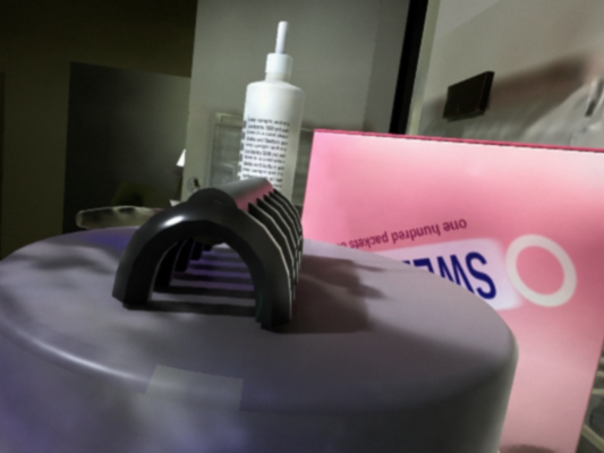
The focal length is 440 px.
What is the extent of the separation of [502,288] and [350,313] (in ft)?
0.460

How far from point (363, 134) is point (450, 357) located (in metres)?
0.175

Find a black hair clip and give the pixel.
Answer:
[227,207]

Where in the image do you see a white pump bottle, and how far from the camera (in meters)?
[275, 112], 0.558 meters

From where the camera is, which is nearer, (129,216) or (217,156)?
(129,216)

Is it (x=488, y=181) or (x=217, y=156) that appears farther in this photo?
(x=217, y=156)

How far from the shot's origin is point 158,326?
0.048m

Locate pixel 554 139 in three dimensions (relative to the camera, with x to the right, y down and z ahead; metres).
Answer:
(0.300, -0.103, 0.536)

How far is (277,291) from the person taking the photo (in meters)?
0.051

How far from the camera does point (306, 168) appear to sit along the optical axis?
184.9 cm

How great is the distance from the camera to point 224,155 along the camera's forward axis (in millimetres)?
2027

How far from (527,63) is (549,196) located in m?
0.527

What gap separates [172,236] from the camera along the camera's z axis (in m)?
0.051

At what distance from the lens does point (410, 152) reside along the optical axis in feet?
0.664

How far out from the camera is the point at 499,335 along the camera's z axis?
6.2cm

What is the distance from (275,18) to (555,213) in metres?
1.913

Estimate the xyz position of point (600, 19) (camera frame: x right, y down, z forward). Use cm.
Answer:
(32.0, -22.3, 48.8)

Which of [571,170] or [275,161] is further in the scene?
[275,161]

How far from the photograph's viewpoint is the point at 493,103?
0.681 m
